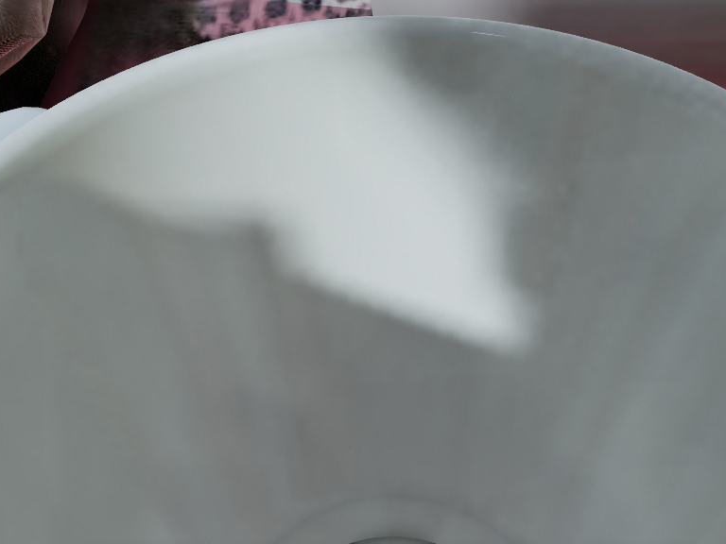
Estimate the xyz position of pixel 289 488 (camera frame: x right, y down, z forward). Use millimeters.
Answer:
(-13, 38, 130)

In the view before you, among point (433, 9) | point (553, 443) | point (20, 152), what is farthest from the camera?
point (433, 9)

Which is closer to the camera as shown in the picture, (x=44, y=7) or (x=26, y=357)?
(x=26, y=357)

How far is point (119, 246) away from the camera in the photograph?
8.2 cm

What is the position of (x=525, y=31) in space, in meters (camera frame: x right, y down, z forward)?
(0.018, -0.026, 0.080)

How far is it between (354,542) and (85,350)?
0.269ft

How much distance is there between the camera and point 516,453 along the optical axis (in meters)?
0.120

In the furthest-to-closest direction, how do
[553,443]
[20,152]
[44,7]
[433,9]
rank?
1. [44,7]
2. [433,9]
3. [553,443]
4. [20,152]

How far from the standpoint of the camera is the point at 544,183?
89 mm

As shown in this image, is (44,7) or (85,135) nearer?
(85,135)

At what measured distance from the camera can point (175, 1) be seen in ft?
0.831

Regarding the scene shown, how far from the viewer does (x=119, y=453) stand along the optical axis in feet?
0.295

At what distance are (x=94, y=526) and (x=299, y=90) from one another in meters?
0.055

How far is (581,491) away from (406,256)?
1.77 inches

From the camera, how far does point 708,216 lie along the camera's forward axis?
75mm

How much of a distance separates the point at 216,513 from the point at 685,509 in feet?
0.226

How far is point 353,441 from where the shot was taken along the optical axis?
13.0 centimetres

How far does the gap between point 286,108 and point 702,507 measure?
2.59 inches

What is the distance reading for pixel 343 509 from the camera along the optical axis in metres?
0.141

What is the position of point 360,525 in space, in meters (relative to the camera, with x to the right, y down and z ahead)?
(0.000, 0.049, 0.143)

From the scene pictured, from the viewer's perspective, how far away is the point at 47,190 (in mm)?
71

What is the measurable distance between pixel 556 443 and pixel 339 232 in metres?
0.047

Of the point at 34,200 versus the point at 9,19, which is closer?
the point at 34,200
